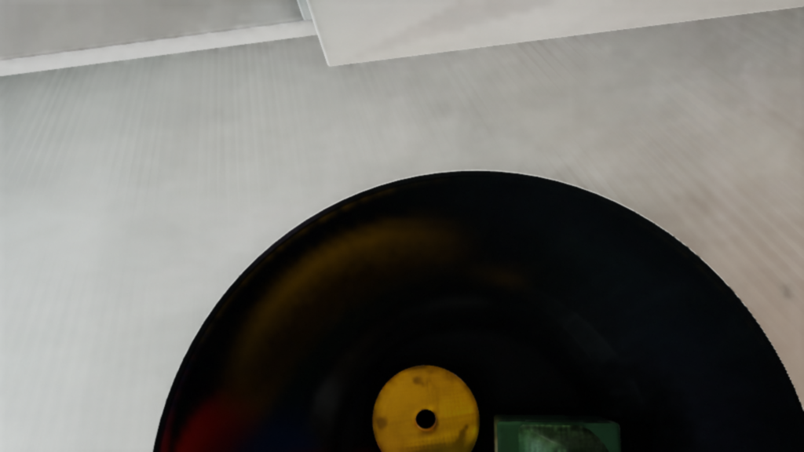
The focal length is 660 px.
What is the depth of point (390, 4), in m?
0.164
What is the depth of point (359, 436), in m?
0.232
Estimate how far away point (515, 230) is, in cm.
21.3
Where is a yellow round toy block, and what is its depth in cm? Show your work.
Location: (394, 428)
Edge pixels: (373, 408), (478, 408)
Size in pixels = 478 − 373 = 105 px
Physical size ≈ 3.5 cm
Depth = focal length × physical size ÷ size in pixels = 660 × 3.5 ÷ 105 = 22.0 cm
